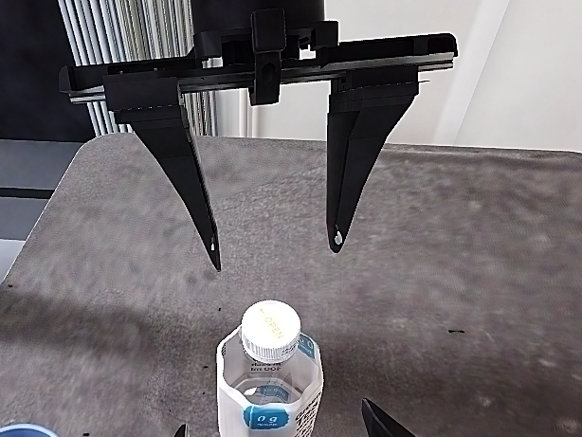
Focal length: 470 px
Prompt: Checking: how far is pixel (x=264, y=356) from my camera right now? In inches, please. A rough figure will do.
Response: The camera is separated from pixel (x=264, y=356) by 9 inches.

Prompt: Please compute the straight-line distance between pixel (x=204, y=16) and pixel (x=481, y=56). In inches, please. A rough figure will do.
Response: The straight-line distance between pixel (x=204, y=16) and pixel (x=481, y=56) is 47 inches.

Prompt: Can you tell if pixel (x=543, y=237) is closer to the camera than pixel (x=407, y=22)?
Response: Yes

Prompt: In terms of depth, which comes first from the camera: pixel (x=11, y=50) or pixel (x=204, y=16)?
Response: Comparing pixel (x=11, y=50) and pixel (x=204, y=16), the smaller distance from the camera belongs to pixel (x=204, y=16).

